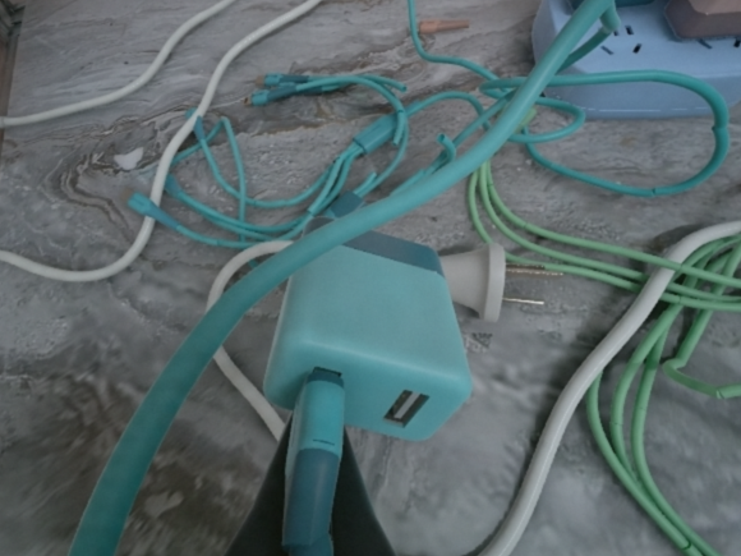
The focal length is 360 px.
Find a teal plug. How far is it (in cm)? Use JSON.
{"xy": [367, 350], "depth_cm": 6.7}
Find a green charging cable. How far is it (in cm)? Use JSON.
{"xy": [653, 344], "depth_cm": 14.1}
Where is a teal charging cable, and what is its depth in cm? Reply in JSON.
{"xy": [164, 395], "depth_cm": 3.4}
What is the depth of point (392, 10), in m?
0.270
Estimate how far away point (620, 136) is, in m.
0.194
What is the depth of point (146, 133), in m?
0.254
